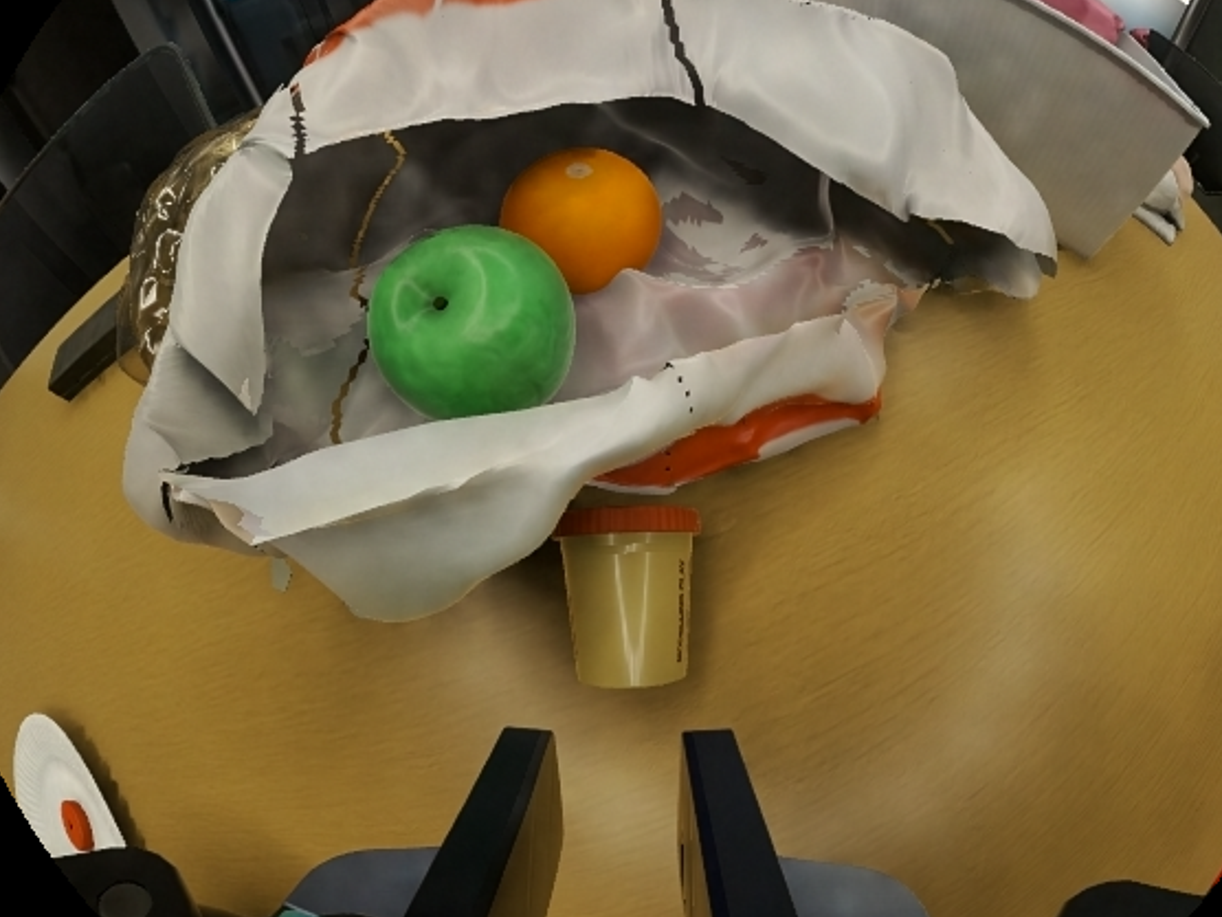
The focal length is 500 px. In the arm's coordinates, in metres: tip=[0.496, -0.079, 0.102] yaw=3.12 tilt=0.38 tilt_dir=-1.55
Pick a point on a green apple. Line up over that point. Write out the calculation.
Green apple: pixel (513, 335)
Where the gripper would land: (641, 700)
Offset right in the image: about -0.039 m
Offset up in the image: about 0.112 m
Image right, in the arm's axes = (cos(yaw), sin(yaw)) = (cos(3.12), sin(3.12)) = (-1.000, 0.022)
Image up, in the arm's axes = (-sin(yaw), cos(yaw)) = (-0.022, -1.000)
Move = offset right * image right + offset up * image up = -0.039 * (-1.000, 0.022) + 0.112 * (-0.022, -1.000) = (0.037, -0.113) m
New position = tip + move = (0.496, -0.079) + (0.037, -0.113) = (0.533, -0.192) m
Distance to move = sqrt(0.037^2 + (-0.113)^2) = 0.119 m
Lined up already (within 0.02 m)? 0.119 >= 0.02, so no
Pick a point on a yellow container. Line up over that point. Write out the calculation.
Yellow container: pixel (634, 649)
Where the gripper would land: (641, 700)
Offset right in the image: about -0.001 m
Offset up in the image: about 0.020 m
Image right, in the arm's axes = (cos(yaw), sin(yaw)) = (cos(3.12), sin(3.12)) = (-1.000, 0.022)
Image up, in the arm's axes = (-sin(yaw), cos(yaw)) = (-0.022, -1.000)
Move = offset right * image right + offset up * image up = -0.001 * (-1.000, 0.022) + 0.020 * (-0.022, -1.000) = (0.001, -0.020) m
New position = tip + move = (0.496, -0.079) + (0.001, -0.020) = (0.497, -0.099) m
Distance to move = sqrt(0.001^2 + (-0.020)^2) = 0.02002 m
Lined up already (within 0.02 m)? 0.02002 >= 0.02, so no
